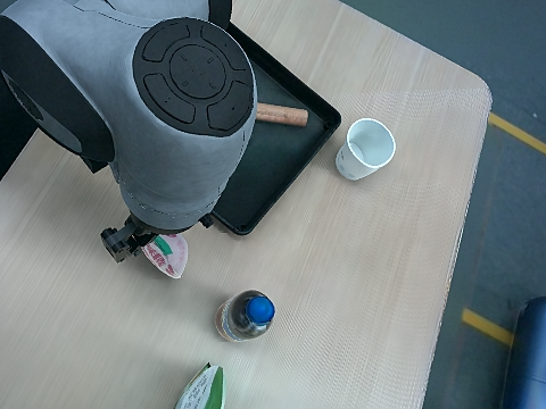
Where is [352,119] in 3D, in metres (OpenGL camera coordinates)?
(0.142, 0.152, -0.843)

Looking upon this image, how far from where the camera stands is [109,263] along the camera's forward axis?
651 mm

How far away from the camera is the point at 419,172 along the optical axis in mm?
848

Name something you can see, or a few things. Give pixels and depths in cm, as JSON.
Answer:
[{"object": "wooden rolling pin", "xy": [272, 113], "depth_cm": 76.4}, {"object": "cola bottle", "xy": [233, 331], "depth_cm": 57.9}]

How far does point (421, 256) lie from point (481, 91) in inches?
15.41

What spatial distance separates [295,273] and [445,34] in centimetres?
167.6

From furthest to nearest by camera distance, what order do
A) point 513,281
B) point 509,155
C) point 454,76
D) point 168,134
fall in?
1. point 509,155
2. point 513,281
3. point 454,76
4. point 168,134

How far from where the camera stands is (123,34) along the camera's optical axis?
25.6 cm

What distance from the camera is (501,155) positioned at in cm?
187.9

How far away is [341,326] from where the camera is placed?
0.718 metres

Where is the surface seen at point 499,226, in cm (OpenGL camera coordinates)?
(84.8, -8.3, -176.8)

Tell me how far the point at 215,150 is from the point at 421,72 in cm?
76.9

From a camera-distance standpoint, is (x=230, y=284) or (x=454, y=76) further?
(x=454, y=76)

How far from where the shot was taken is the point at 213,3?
1.099 feet

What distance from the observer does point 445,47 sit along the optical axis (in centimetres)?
197.9

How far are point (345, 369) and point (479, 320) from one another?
3.640 ft

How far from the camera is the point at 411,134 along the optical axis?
86.9 centimetres

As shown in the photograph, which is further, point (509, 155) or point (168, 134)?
point (509, 155)
